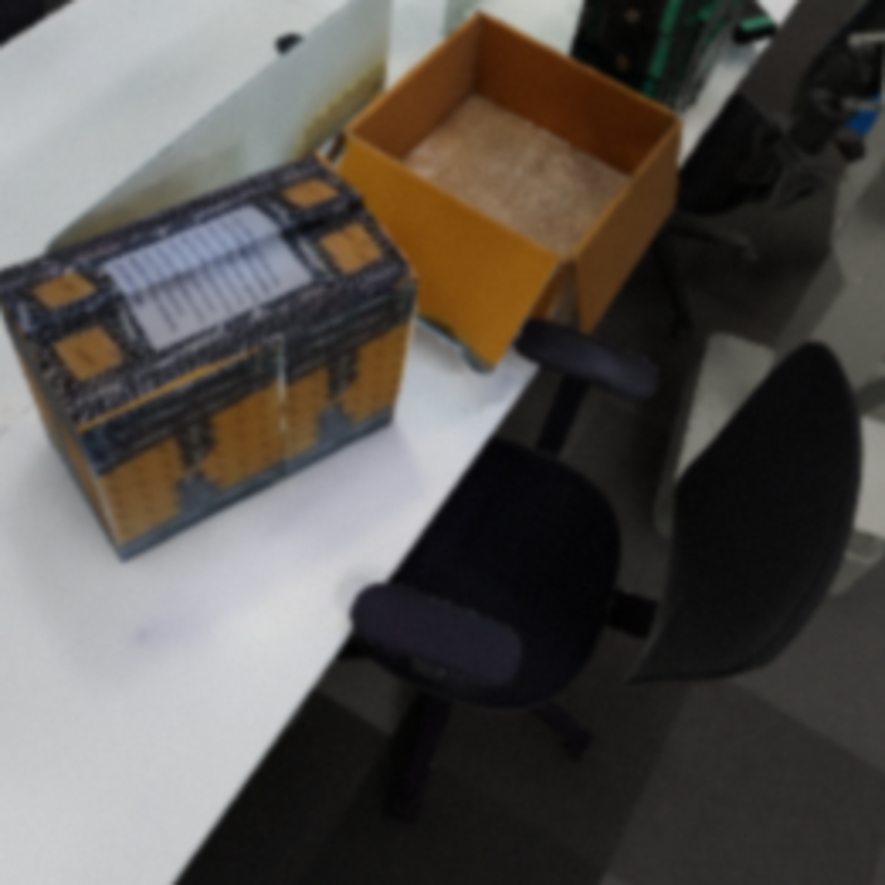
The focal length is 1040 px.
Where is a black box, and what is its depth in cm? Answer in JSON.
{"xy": [622, 42], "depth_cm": 198.1}
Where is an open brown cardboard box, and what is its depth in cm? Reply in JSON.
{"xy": [517, 76], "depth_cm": 208.4}
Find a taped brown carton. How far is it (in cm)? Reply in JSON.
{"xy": [239, 300], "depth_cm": 132.0}
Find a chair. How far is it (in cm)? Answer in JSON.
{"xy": [757, 574], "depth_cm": 149.2}
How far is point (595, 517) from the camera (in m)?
1.872
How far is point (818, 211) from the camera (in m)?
3.290
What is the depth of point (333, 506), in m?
1.604
